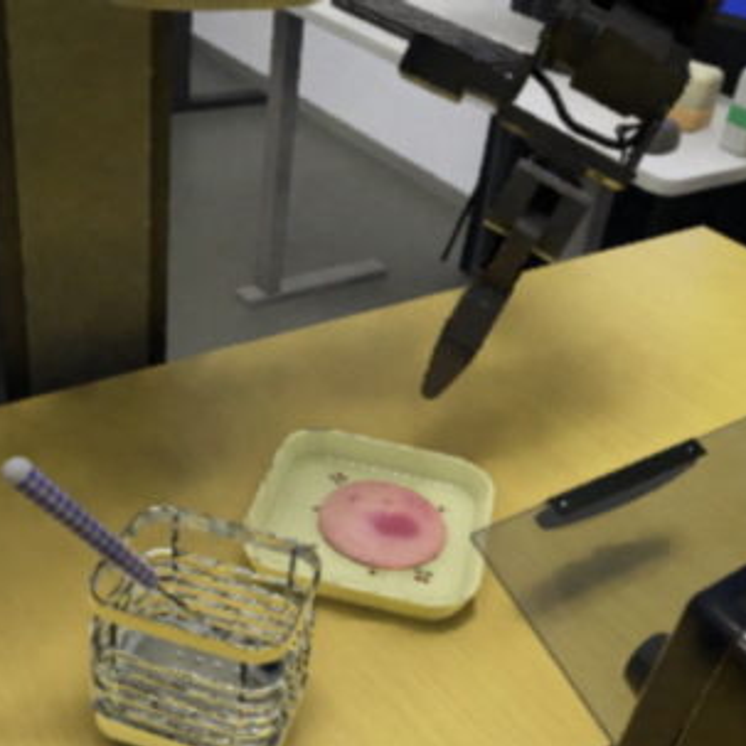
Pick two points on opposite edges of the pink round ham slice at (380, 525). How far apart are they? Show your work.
Actual span ≈ 8.9 cm
Edge pixels: (318, 515), (448, 536)
Span in pixels = sqrt((448 - 318)^2 + (536 - 515)^2) = 132 px
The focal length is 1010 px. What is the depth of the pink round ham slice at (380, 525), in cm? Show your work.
Depth = focal length * actual span / span in pixels = 1010 * 8.9 / 132 = 68.1 cm
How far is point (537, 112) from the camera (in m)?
1.481
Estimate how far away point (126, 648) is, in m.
0.548
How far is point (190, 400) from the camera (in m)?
0.783
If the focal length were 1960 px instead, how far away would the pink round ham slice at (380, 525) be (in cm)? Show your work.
Depth = focal length * actual span / span in pixels = 1960 * 8.9 / 132 = 132.2 cm
